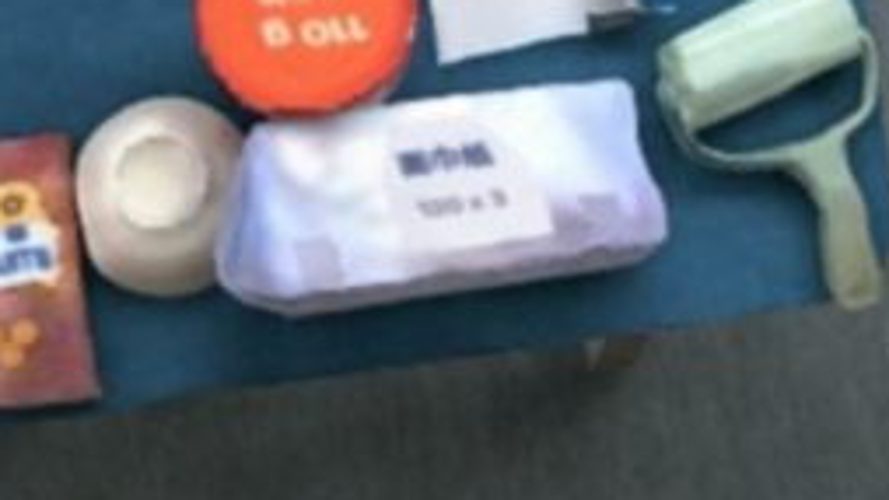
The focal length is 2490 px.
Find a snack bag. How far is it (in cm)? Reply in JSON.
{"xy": [8, 326], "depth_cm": 139.9}
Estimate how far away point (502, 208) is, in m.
1.34
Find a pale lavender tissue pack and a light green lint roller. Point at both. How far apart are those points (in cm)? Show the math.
Pale lavender tissue pack: pixel (481, 173), depth ≈ 134.6 cm
Light green lint roller: pixel (747, 43), depth ≈ 142.5 cm
Difference in the image plane ≈ 16.8 cm
Depth difference = 142.5 - 134.6 = 7.9 cm
Total distance = √(difference in the image plane² + depth difference²) = √(16.8² + 7.9²) = 18.6 cm
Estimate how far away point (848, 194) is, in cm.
143.3
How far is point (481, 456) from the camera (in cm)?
217.7
